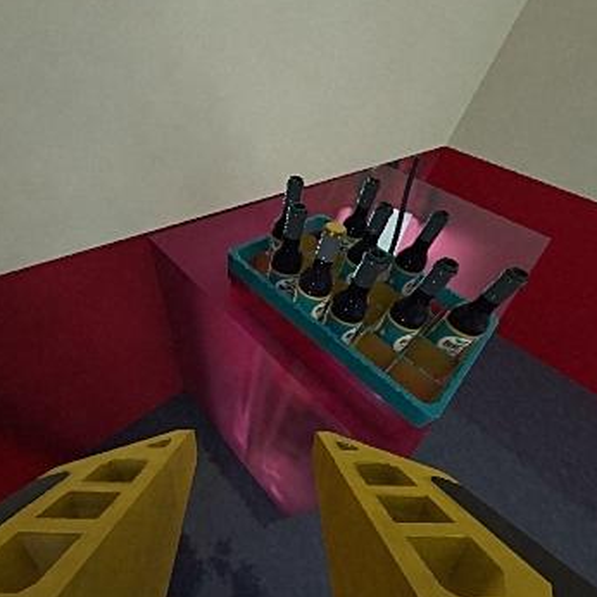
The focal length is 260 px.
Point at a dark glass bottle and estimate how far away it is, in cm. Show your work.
Pixel: (311, 299)
Edges: (305, 308), (342, 224)
Size in the image = √((342 - 305)² + (308 - 224)²) = 92 px
True size ≈ 12.4 cm
Depth = focal length × true size / size in the image = 260 × 12.4 / 92 = 35.0 cm
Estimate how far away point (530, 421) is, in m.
1.392
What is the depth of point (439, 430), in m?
1.292
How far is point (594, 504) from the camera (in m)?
1.168
